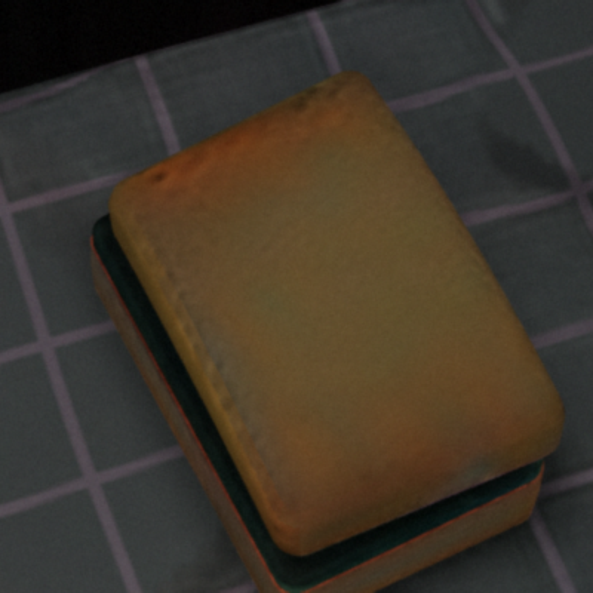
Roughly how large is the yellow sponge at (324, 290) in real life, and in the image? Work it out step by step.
Real span ≈ 9.9 cm
Endpoints: (237, 123), (434, 502)
Span in pixels = √((434 − 237)² + (502 − 123)²) = 427 px
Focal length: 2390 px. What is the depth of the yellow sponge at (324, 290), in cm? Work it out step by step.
Distance = focal length × real span ÷ span in pixels = 2390 × 9.9 ÷ 427 = 55.4 cm
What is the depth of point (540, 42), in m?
0.622
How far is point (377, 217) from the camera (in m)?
0.526
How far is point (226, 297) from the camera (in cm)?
51.7
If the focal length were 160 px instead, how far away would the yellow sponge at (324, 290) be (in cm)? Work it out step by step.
Distance = focal length × real span ÷ span in pixels = 160 × 9.9 ÷ 427 = 3.7 cm
